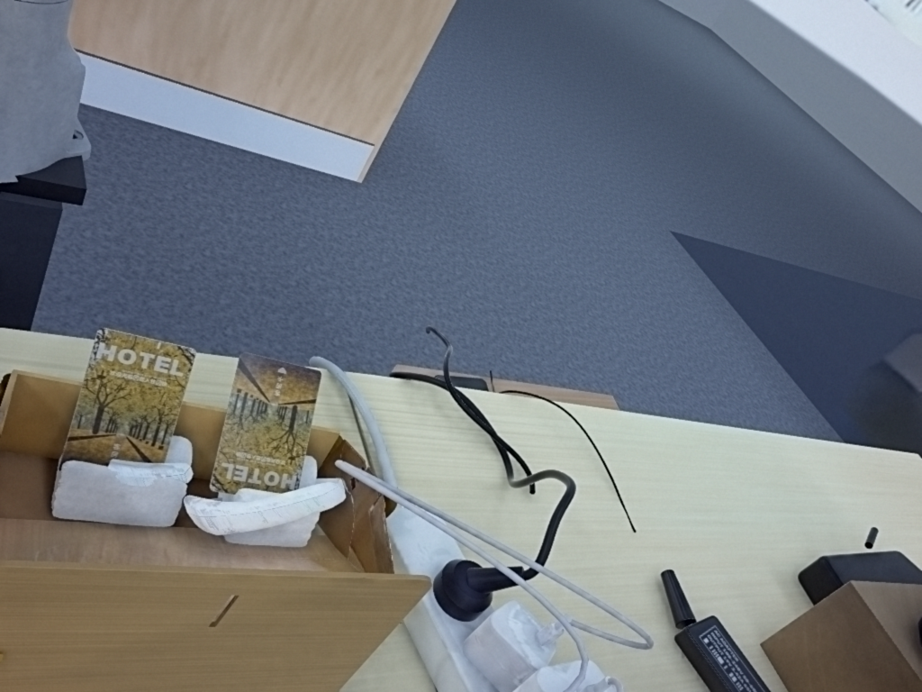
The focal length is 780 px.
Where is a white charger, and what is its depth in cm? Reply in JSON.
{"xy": [497, 641], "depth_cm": 45.9}
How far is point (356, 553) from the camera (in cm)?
48.4
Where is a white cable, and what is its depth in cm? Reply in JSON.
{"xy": [401, 498], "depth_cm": 39.2}
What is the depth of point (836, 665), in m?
0.621
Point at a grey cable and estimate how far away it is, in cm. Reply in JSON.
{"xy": [349, 384], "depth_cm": 62.3}
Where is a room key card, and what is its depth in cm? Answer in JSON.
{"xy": [131, 401], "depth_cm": 44.4}
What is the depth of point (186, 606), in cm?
32.5
